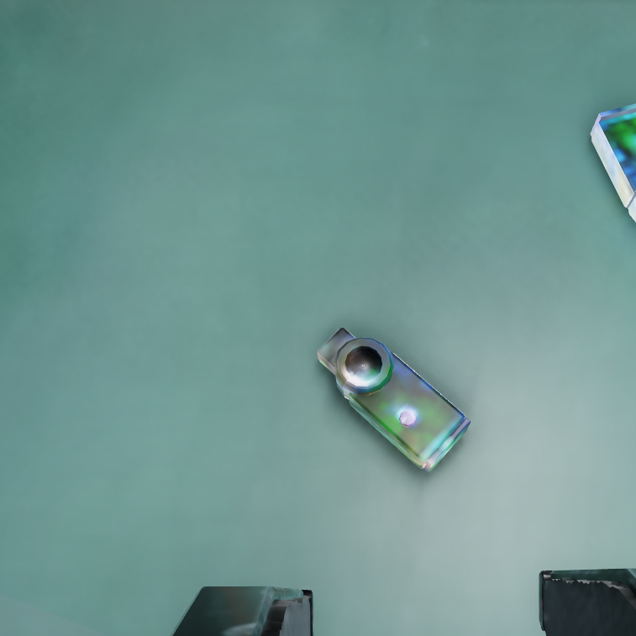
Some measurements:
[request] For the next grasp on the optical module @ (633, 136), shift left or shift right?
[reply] Right.
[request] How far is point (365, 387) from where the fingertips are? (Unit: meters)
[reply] 0.058 m.
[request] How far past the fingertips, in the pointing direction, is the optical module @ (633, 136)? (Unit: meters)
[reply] 0.082 m.
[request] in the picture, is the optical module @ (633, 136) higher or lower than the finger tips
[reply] Higher.
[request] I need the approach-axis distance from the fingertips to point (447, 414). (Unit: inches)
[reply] 2.2 in.
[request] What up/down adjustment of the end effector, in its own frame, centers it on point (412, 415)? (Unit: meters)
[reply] 0.012 m up.
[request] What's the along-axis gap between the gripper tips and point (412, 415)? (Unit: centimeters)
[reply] 5.4 cm.
